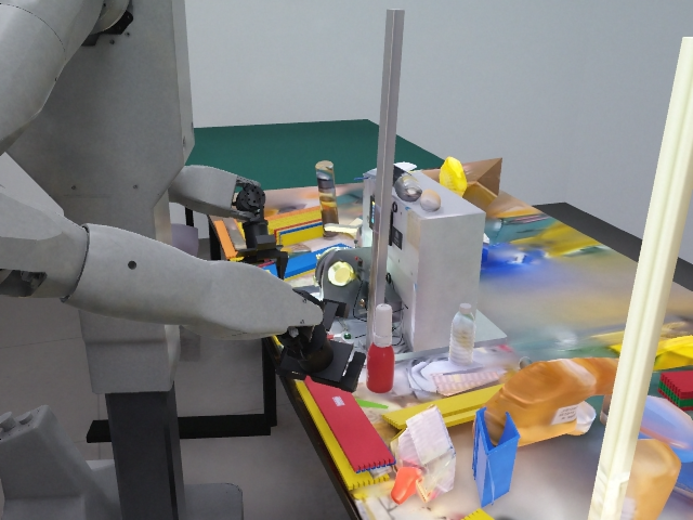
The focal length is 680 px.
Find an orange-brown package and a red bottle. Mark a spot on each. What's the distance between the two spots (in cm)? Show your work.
Orange-brown package: pixel (539, 416), depth ≈ 117.9 cm
Red bottle: pixel (378, 374), depth ≈ 140.3 cm
Gap across the image ≈ 27.1 cm
Depth gap = 140.3 − 117.9 = 22.4 cm
Distance = √(gap across the image² + depth gap²) = √(27.1² + 22.4²) = 35.2 cm
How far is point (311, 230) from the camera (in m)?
2.240
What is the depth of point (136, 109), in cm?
114.5
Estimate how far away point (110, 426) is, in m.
1.420
